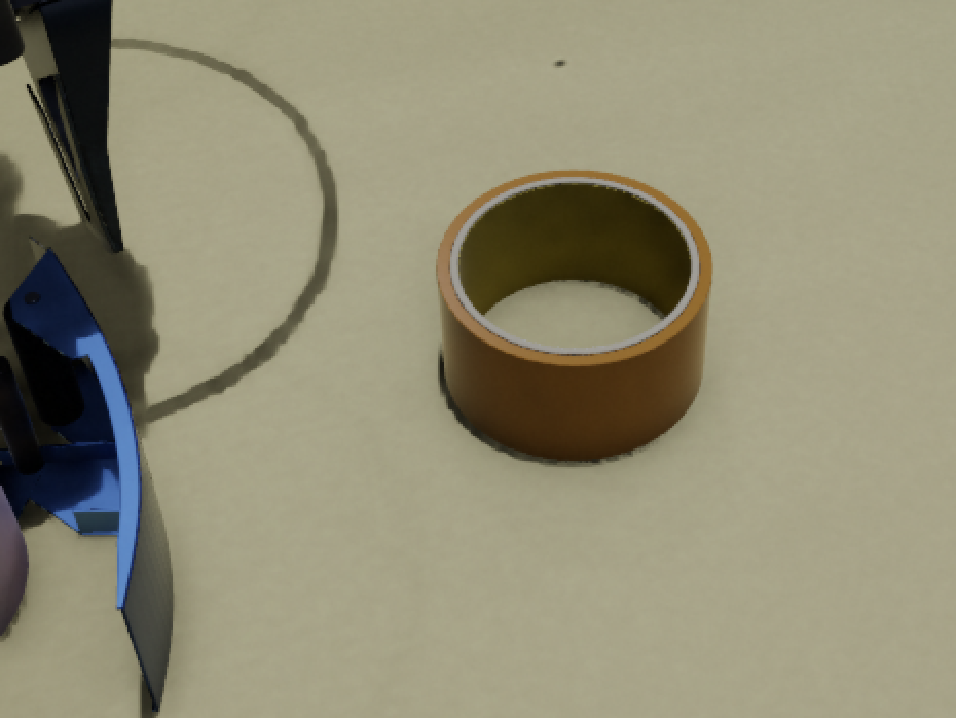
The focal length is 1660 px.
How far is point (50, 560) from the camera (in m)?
0.515
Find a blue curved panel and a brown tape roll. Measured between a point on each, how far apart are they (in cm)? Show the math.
Blue curved panel: at (75, 474), depth ≈ 53.6 cm
Brown tape roll: at (545, 233), depth ≈ 58.8 cm
Gap in the image plane ≈ 16.8 cm
Depth gap = 58.8 − 53.6 = 5.2 cm
Total distance = √(gap in the image plane² + depth gap²) = √(16.8² + 5.2²) = 17.6 cm
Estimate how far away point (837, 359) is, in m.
0.587
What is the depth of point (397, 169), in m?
0.646
